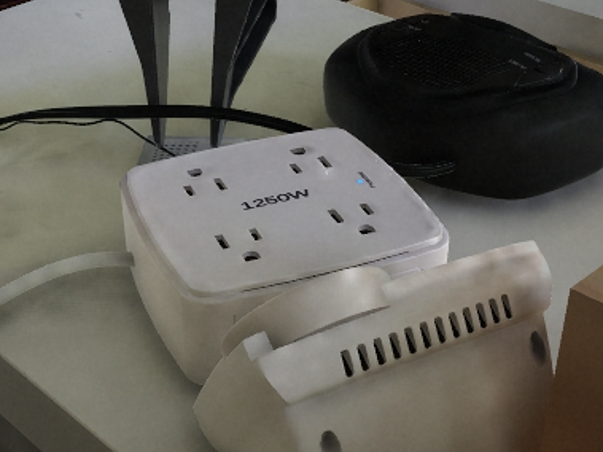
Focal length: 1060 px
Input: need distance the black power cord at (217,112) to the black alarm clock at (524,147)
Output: 13.5 cm
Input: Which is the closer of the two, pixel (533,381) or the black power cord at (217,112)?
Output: pixel (533,381)
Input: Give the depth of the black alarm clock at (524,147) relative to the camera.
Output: 45.9 cm
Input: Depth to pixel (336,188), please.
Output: 41.1 cm
